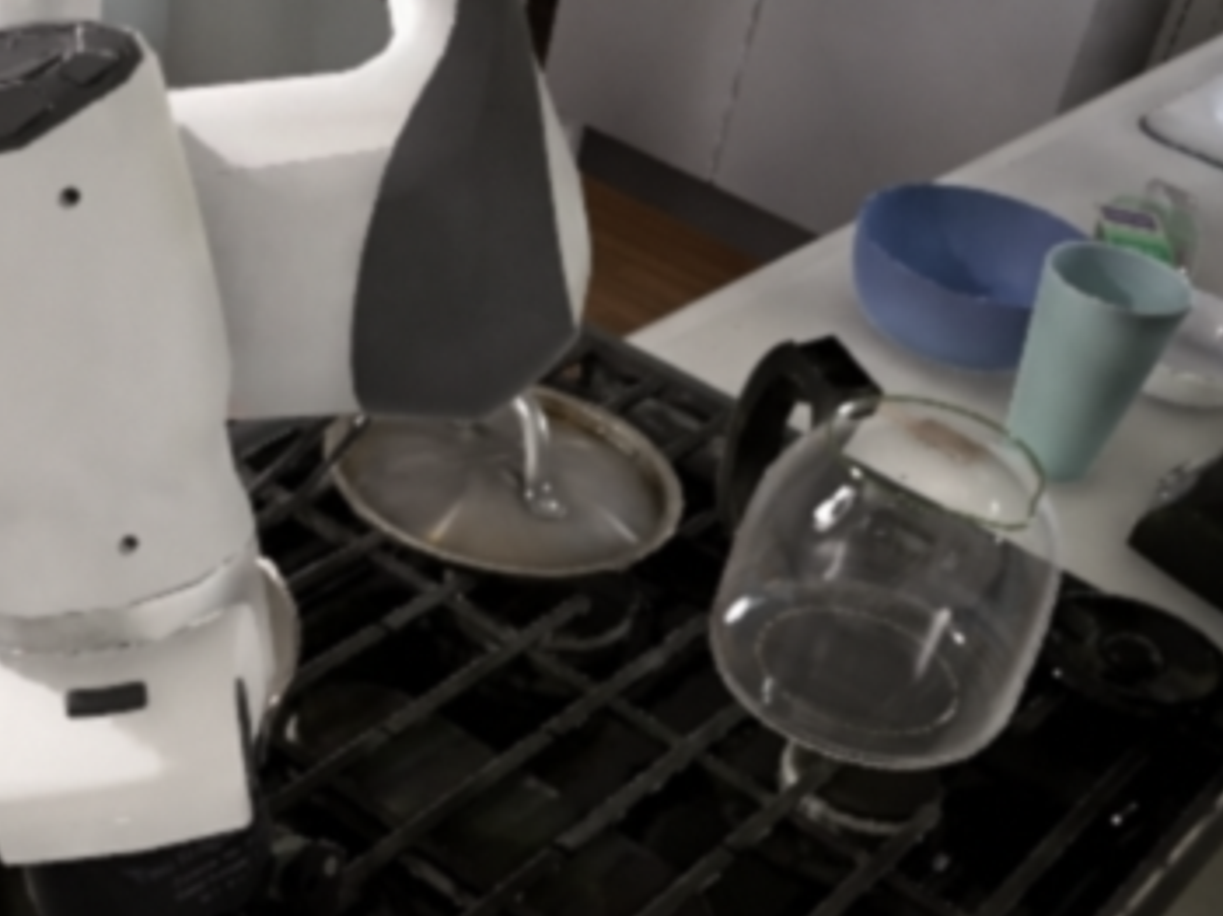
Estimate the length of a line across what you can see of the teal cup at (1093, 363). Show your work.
Physical size ≈ 7.3 cm
Endpoints: (1031, 326), (1139, 391)
Size in the image = √((1139 − 1031)² + (391 − 326)²) = 126 px
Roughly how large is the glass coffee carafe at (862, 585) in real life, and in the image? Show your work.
Physical size ≈ 17.8 cm
Endpoints: (800, 742), (936, 402)
Size in the image = √((936 − 800)² + (742 − 402)²) = 366 px
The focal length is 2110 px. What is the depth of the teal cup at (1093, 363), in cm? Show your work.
Depth = focal length × physical size / size in the image = 2110 × 7.3 / 126 = 122.2 cm
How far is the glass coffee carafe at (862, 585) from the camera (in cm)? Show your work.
Depth = focal length × physical size / size in the image = 2110 × 17.8 / 366 = 102.6 cm
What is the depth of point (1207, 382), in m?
1.372
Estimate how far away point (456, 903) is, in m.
0.980
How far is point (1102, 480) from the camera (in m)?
1.311
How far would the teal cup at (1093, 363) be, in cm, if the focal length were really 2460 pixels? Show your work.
Depth = focal length × physical size / size in the image = 2460 × 7.3 / 126 = 142.5 cm
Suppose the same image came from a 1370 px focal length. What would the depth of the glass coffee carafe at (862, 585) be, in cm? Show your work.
Depth = focal length × physical size / size in the image = 1370 × 17.8 / 366 = 66.6 cm
